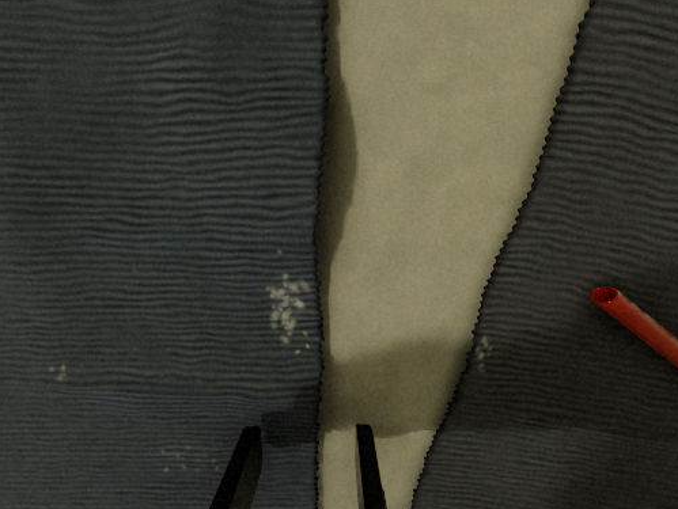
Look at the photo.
How far into the scene is the red tube seen at (633, 318), counting from the camera? Tell me briefly. Answer: Somewhere near 3.2 in.
Check whether the distance from the camera to the point at (16, 84) is below 1.4 in. Answer: no
Any idea how far the point at (277, 41) is from the red tube seen at (633, 318)? Tell me briefly. Answer: 6.0 in or so.
What's the depth to the point at (261, 6)? Tell me briefly. Answer: Roughly 2.6 in from the viewpoint.
The point at (317, 135) — depth? Tell me briefly. Answer: Its depth is about 2.7 in.
What's the camera depth reading for the point at (161, 106)? Tell me briefly. Answer: That's 2.8 in.
How far away from the viewer does the point at (277, 41) sit? Tell me briefly. Answer: The depth is 2.7 in.
